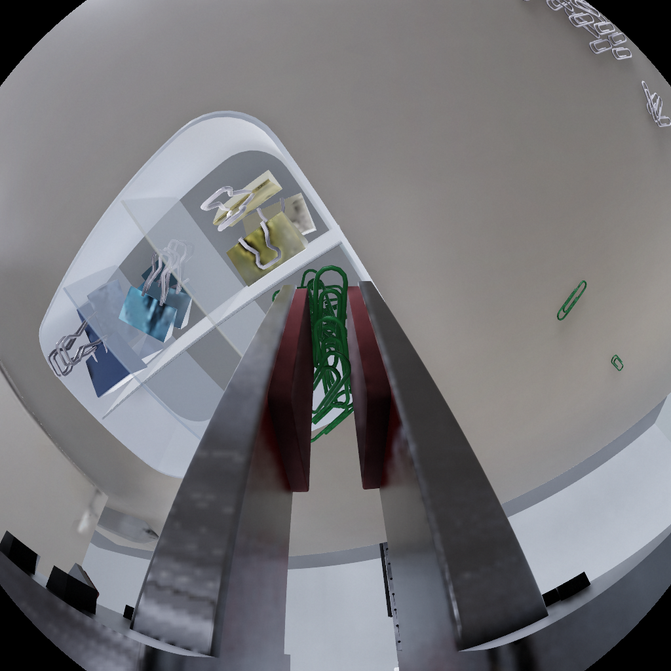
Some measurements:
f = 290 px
The camera is separated from the yellow binder clips at (236, 208) by 3 in.
Checking pixel (455, 639) against the teal binder clips at (136, 312), the one with less depth is pixel (455, 639).
Depth comparison of pixel (221, 160) and pixel (428, 408): the farther is pixel (221, 160).
The depth at pixel (77, 267) is 3 in.
The distance between the lens and pixel (82, 510) is 7 in.
Pixel (99, 264) lies at roughly 4 in from the camera.
The real-world distance between the teal binder clips at (136, 312) and the yellow binder clips at (236, 208) is approximately 2 in.
